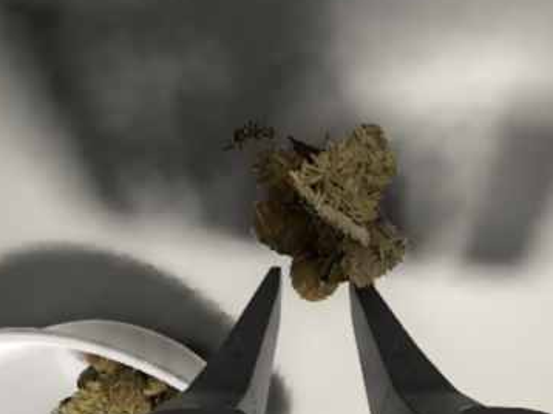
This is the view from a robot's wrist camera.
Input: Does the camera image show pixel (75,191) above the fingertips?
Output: Yes.
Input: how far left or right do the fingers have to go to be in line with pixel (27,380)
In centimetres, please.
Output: 19.3 cm left.
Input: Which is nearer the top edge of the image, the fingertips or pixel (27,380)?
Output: The fingertips.
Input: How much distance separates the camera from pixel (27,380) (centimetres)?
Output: 23.0 cm.
